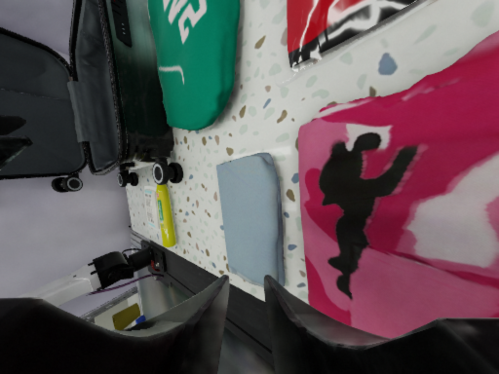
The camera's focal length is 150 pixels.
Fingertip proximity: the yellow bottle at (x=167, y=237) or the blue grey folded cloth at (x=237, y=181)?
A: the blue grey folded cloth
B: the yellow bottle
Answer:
A
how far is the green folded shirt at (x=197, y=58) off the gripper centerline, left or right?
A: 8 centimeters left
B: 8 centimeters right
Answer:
A
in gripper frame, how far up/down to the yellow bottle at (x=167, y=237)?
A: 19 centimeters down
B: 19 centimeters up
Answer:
A
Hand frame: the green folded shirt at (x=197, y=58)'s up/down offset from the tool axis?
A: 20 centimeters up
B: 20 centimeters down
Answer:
A
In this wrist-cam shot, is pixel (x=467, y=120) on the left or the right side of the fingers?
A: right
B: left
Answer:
A
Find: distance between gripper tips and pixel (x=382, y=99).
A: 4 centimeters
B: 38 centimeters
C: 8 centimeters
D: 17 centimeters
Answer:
D
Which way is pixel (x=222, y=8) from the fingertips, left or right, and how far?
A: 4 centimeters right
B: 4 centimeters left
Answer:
B
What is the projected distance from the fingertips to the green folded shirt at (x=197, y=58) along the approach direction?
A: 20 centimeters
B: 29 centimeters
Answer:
A
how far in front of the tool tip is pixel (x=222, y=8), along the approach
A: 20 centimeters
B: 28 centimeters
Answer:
A
